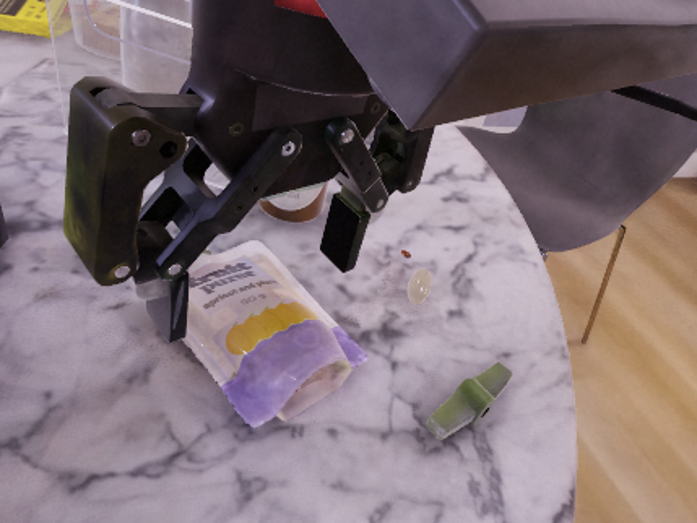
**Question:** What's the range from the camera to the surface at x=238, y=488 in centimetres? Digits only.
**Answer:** 22.8

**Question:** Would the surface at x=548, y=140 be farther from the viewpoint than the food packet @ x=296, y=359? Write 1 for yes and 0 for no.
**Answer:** 1

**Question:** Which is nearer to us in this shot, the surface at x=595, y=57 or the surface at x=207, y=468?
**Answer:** surface at x=595, y=57

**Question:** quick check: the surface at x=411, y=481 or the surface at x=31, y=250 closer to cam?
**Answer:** surface at x=411, y=481

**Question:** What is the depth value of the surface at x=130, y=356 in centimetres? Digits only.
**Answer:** 26.4

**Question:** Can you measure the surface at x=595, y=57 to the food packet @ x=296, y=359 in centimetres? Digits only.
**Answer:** 18.5

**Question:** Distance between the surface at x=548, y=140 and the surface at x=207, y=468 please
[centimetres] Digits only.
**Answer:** 128.8

